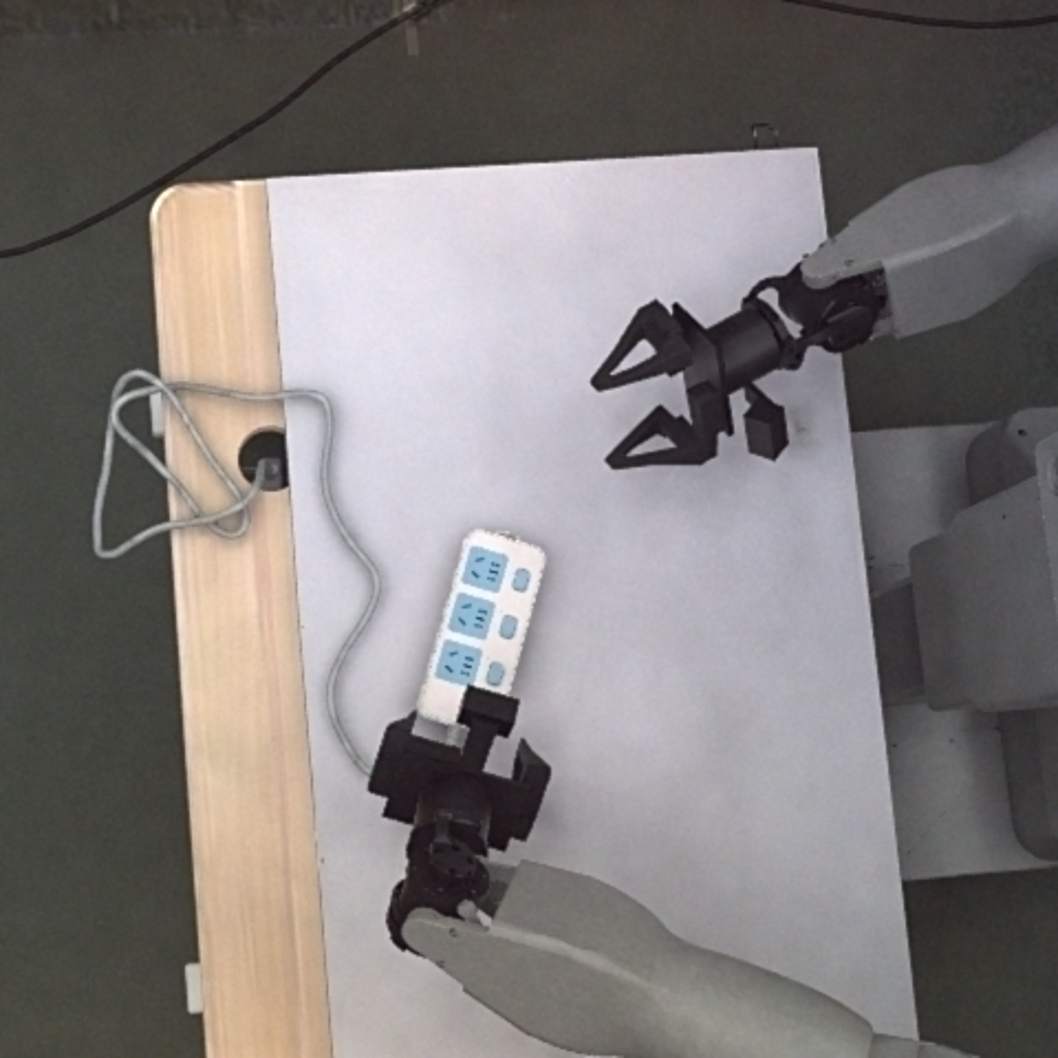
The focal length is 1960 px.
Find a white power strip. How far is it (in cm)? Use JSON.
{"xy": [483, 627], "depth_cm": 166.4}
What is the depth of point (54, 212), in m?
2.402
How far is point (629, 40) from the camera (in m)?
2.519
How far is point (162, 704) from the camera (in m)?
2.316
